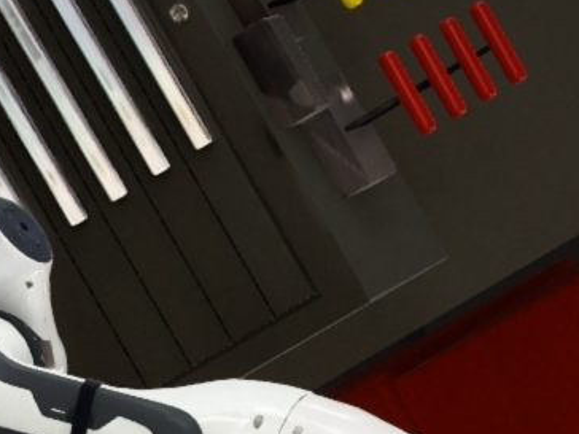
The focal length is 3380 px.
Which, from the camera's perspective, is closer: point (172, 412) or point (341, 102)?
point (172, 412)

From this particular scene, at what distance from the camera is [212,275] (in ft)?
11.070

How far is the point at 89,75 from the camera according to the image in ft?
11.103

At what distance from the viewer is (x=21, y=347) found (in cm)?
264.3

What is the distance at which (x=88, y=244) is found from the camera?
134.19 inches

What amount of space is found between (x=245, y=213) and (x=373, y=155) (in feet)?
0.581

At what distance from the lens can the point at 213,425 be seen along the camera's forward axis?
8.425 ft

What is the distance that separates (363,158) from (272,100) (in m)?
0.126

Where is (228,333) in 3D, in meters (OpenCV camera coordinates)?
(-0.061, 0.116, 3.383)

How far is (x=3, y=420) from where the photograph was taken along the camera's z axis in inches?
101.52

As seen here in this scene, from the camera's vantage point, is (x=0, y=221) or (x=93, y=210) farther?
(x=93, y=210)

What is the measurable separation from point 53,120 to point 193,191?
16.3cm

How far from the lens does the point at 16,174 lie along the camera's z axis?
11.225 ft

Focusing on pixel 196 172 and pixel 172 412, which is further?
pixel 196 172

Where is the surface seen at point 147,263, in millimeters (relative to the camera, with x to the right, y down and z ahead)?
(-143, 46, 3393)

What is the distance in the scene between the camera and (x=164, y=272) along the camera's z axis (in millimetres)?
3389

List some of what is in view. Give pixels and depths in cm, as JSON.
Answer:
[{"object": "yellow hex key", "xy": [352, 0], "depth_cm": 339.6}, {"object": "red hex key", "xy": [458, 105], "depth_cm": 340.4}, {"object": "chest drawer", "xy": [93, 145], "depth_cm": 338.1}]

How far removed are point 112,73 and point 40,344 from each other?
73.3 cm
